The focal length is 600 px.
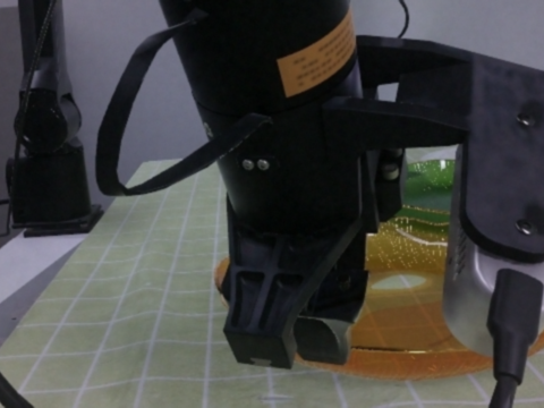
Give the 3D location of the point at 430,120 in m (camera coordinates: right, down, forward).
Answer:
(0.046, -0.024, 0.178)

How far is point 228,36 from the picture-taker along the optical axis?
0.167m

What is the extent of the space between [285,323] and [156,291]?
12.85 inches

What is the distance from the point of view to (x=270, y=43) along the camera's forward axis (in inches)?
6.61

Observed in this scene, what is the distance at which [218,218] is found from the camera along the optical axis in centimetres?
72.3

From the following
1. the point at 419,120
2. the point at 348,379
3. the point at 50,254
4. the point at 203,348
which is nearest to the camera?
the point at 419,120

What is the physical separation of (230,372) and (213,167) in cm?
68.4

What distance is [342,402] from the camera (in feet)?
1.111

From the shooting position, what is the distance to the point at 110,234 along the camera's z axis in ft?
2.253

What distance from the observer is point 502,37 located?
4.521 feet

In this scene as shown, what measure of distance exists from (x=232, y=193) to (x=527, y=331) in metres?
0.114

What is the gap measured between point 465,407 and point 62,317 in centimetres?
30.4

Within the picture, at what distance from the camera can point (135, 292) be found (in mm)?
501

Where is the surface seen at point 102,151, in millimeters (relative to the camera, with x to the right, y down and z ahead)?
(-41, -13, 143)

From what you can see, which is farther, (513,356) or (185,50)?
(185,50)

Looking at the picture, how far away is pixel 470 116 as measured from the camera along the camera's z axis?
0.182m

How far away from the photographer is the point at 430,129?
0.180m

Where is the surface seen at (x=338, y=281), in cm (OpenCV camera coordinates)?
(2.3, 2.8, 21.4)

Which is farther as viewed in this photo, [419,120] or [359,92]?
[359,92]

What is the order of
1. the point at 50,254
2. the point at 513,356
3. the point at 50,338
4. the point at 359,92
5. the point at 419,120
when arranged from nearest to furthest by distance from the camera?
the point at 513,356
the point at 419,120
the point at 359,92
the point at 50,338
the point at 50,254

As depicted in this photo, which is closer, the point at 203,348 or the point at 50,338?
the point at 203,348

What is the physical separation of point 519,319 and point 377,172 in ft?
0.295

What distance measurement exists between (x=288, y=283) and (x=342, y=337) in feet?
0.176
